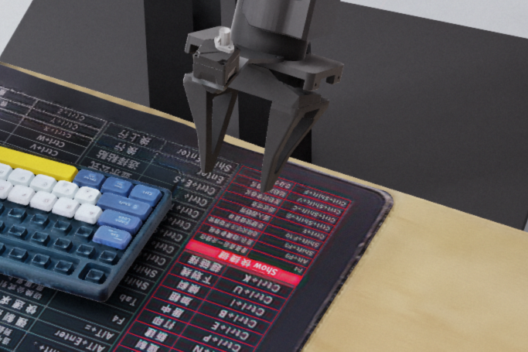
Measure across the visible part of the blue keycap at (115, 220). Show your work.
Physical span ~ 3.2 cm
Edges: (99, 216), (139, 227)
Apparent span = sqrt((139 - 99)**2 + (227 - 216)**2) = 41 px
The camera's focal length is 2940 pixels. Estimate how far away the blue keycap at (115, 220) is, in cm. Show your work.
Depth = focal length * physical span / apparent span = 2940 * 3.2 / 41 = 229.5 cm
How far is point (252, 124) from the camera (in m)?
2.908
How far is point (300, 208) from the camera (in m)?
2.278
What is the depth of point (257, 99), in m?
2.884
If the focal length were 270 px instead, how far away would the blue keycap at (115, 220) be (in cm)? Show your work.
Depth = focal length * physical span / apparent span = 270 * 3.2 / 41 = 21.1 cm
